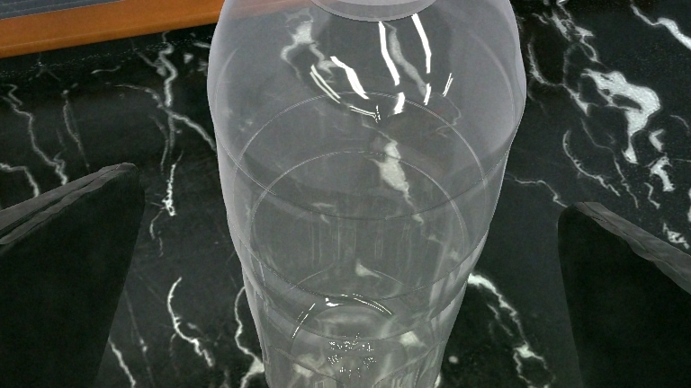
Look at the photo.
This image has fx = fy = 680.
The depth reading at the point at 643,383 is 10.5 cm.
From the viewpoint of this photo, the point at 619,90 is 34.1 cm away.
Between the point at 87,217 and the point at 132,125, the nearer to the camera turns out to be the point at 87,217.
